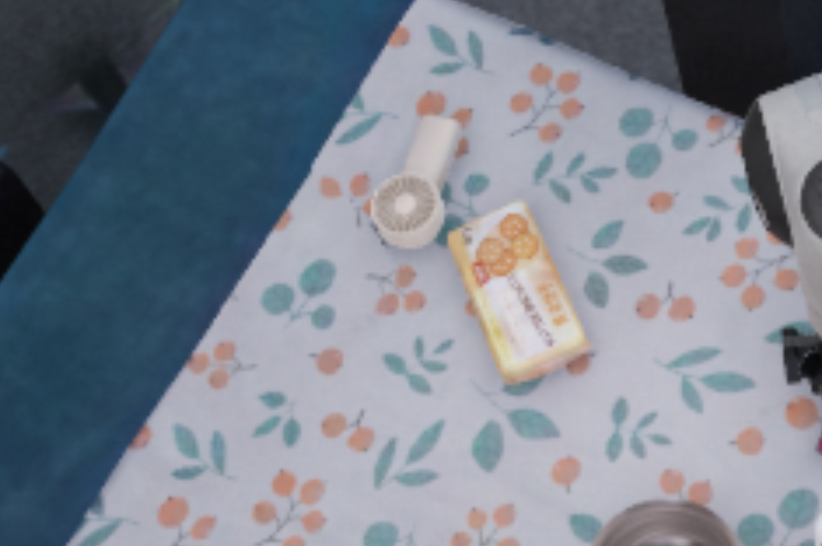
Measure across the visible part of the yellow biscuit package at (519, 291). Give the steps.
Actual size ≈ 7.8 cm
Edges: (476, 311), (559, 274)
Size in the image = √((559 − 476)² + (311 − 274)²) = 91 px
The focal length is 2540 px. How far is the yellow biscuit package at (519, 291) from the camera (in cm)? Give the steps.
Depth = focal length × actual size / size in the image = 2540 × 7.8 / 91 = 217.7 cm
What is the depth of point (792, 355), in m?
2.00
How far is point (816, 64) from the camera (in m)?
2.48
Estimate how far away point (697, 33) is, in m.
2.47
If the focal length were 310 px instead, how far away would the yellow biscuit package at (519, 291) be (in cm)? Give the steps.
Depth = focal length × actual size / size in the image = 310 × 7.8 / 91 = 26.6 cm
